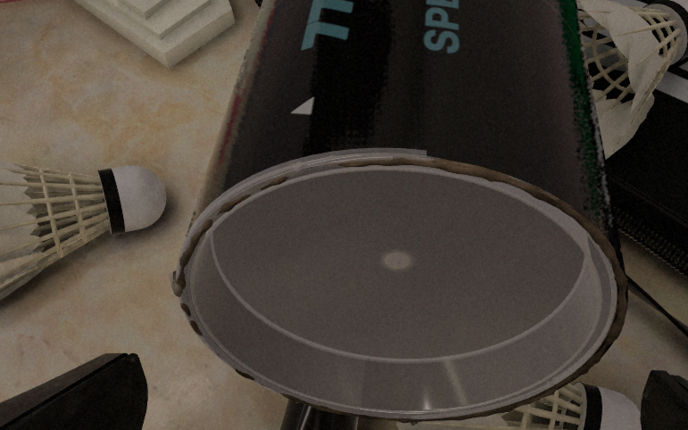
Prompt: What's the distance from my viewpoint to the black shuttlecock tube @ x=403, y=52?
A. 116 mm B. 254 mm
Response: A. 116 mm

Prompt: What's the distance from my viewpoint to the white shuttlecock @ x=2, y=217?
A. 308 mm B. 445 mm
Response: A. 308 mm

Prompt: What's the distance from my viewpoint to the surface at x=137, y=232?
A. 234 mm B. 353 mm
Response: B. 353 mm

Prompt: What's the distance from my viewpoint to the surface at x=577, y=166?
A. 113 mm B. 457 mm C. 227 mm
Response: A. 113 mm

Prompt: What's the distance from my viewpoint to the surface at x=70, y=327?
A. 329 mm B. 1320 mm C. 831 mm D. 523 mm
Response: A. 329 mm

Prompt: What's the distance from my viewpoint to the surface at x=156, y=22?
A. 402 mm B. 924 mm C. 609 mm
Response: A. 402 mm

